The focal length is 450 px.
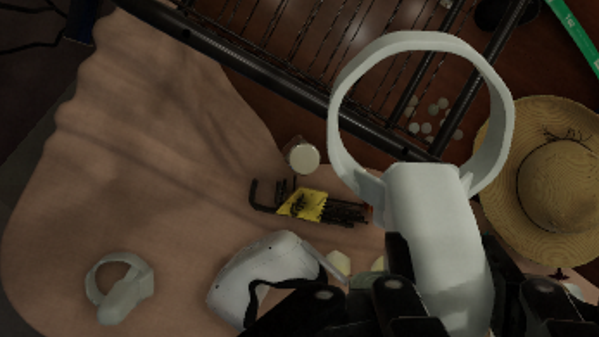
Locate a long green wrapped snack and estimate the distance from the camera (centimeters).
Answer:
(587, 50), 68.2 centimeters

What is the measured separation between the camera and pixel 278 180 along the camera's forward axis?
738mm

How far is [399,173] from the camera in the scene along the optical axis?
18.9 centimetres

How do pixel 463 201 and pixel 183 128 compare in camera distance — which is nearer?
pixel 463 201

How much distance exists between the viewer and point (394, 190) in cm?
18.2

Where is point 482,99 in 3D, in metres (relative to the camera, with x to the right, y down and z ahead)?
(0.309, -0.116, 0.733)

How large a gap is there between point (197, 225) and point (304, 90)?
501 mm

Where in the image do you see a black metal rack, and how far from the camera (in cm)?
[261, 71], 30.0 cm

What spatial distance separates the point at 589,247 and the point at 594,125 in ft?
0.701

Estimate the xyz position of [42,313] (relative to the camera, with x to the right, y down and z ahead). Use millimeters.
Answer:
(-400, 228, 778)

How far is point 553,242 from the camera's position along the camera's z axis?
744 millimetres

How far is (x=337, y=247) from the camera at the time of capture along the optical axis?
30.73 inches

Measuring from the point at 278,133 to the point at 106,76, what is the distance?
25.7cm

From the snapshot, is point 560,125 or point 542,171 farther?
point 560,125

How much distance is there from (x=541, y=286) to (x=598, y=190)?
65.0 centimetres

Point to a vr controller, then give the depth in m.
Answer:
[463,294], 0.130 m

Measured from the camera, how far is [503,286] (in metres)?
0.126

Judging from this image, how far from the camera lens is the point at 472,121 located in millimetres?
741

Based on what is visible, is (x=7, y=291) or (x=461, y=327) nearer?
(x=461, y=327)

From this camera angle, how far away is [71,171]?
0.724 metres

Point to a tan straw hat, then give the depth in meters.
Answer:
[541, 184], 0.655 meters
